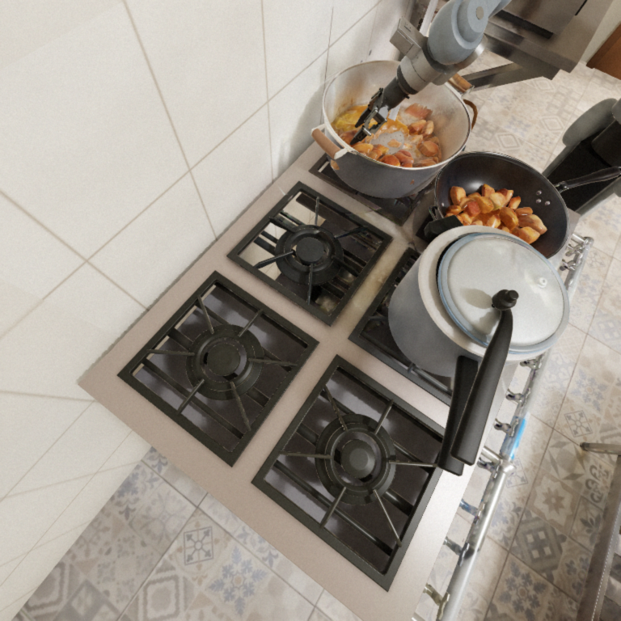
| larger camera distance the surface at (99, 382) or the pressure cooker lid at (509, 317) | the surface at (99, 382) |
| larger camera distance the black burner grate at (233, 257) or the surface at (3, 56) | the black burner grate at (233, 257) |
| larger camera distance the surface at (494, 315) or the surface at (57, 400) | the surface at (57, 400) |
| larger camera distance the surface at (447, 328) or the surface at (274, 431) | the surface at (274, 431) |
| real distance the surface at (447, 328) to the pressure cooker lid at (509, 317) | 86mm |
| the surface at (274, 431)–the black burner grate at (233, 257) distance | 410mm |
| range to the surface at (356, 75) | 813mm |
